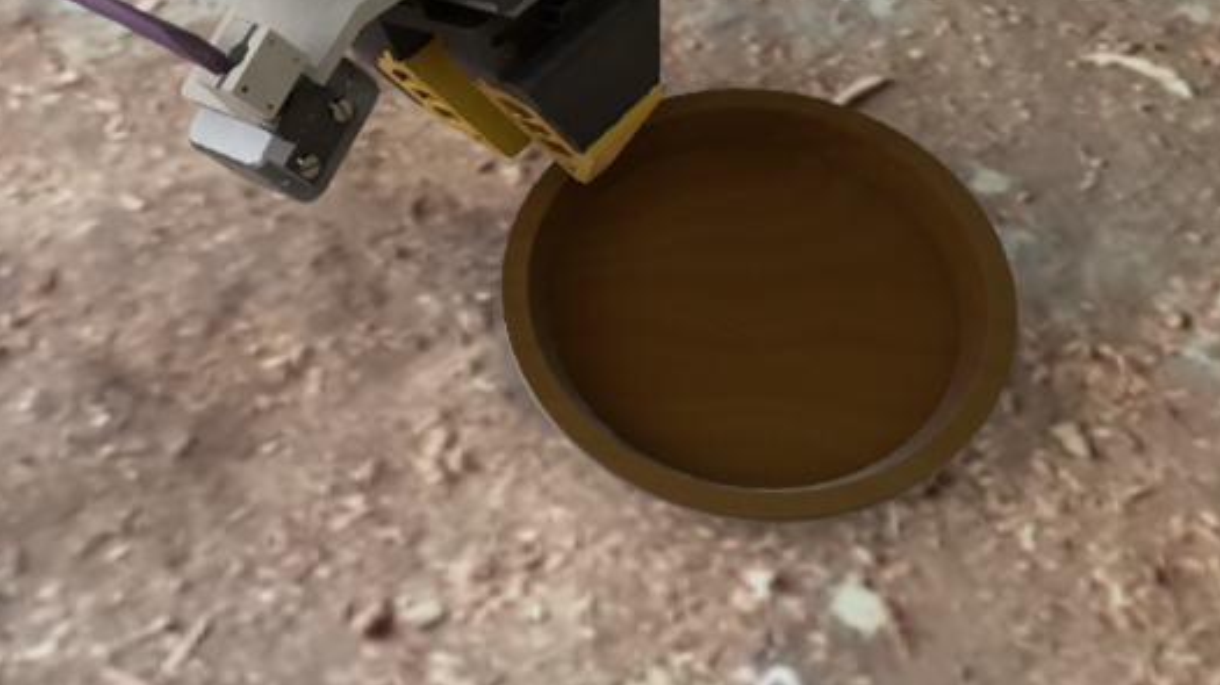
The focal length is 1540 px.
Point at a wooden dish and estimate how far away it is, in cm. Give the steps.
Pixel: (807, 386)
Edge pixels: (502, 306), (1017, 306)
Apparent size = 1017 - 502 = 515 px
True size ≈ 16.1 cm
Distance = focal length · true size / apparent size = 1540 · 16.1 / 515 = 48.1 cm
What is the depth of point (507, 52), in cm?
43.6
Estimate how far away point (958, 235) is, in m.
0.504
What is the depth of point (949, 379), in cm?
48.1
